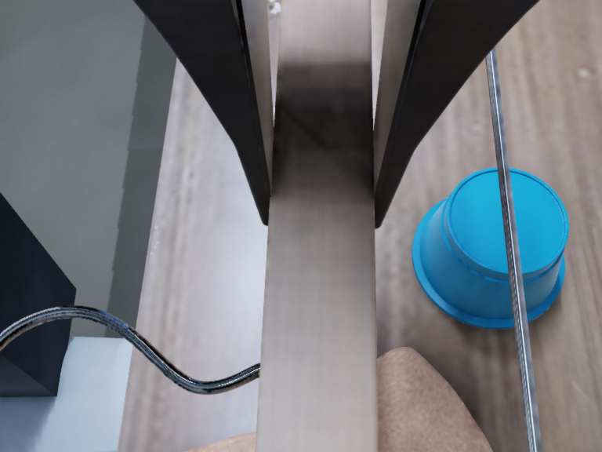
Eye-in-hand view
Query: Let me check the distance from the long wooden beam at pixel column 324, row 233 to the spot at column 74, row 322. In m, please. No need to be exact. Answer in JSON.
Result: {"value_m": 1.16}
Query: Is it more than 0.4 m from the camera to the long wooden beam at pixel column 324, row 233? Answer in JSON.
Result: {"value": false}
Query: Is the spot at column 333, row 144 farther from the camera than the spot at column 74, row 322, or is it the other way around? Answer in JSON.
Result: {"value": "spot at column 74, row 322"}
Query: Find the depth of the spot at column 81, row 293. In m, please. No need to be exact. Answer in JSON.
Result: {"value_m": 1.27}
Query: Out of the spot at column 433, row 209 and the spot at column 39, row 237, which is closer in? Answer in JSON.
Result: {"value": "spot at column 433, row 209"}
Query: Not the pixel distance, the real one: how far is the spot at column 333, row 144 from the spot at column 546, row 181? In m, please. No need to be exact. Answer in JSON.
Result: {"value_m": 0.22}
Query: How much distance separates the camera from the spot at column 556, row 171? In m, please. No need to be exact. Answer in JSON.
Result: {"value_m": 0.38}
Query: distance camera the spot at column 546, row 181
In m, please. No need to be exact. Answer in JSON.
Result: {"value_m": 0.37}
